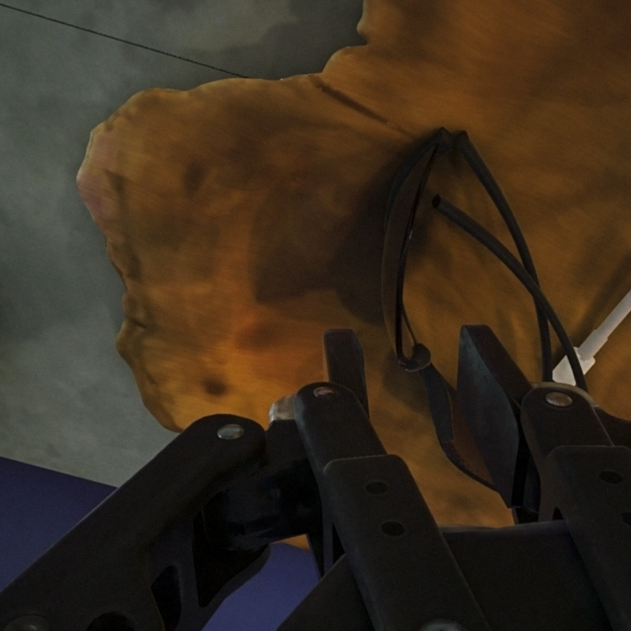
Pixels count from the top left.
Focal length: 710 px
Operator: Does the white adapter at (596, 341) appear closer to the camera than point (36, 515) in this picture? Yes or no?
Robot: yes
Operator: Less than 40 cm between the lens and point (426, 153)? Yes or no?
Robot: yes
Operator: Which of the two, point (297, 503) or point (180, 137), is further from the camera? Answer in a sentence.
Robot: Point (180, 137) is more distant.
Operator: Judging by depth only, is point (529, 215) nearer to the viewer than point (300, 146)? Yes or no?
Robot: no
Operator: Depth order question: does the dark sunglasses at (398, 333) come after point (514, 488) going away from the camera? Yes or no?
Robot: yes
